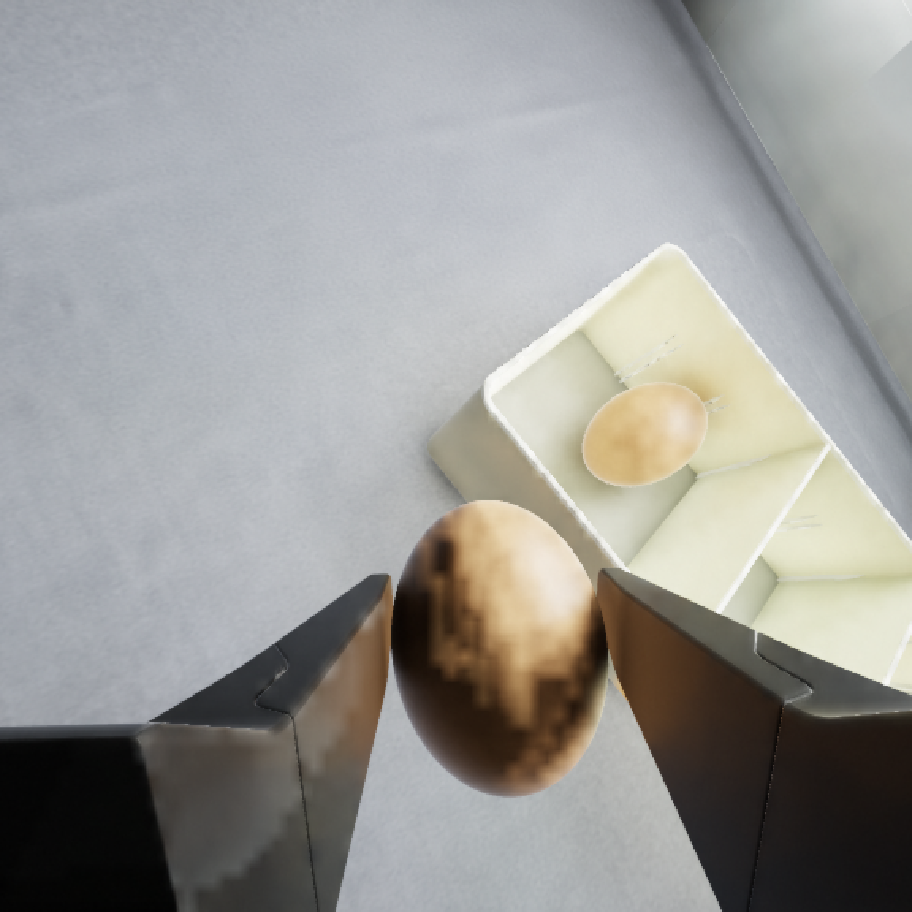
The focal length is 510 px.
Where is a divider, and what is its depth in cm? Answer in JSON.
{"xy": [711, 534], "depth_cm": 21.0}
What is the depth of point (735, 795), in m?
0.063
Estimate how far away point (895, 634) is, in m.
0.197
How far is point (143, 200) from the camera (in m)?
0.210
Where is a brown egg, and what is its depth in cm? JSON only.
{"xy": [509, 626], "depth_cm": 8.4}
